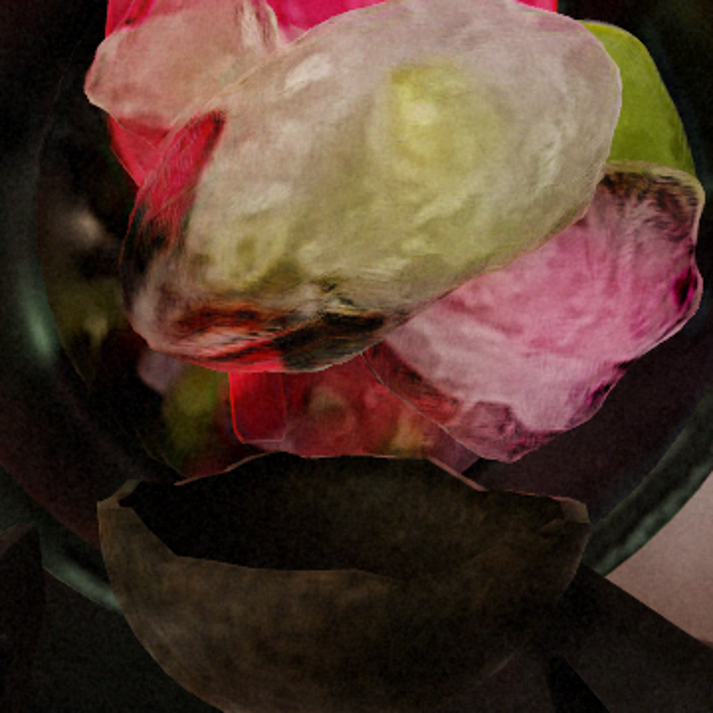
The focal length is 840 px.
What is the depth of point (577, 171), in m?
0.171
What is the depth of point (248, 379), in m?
0.270
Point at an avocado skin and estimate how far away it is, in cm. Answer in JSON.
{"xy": [268, 579], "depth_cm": 7.7}
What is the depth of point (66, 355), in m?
0.319
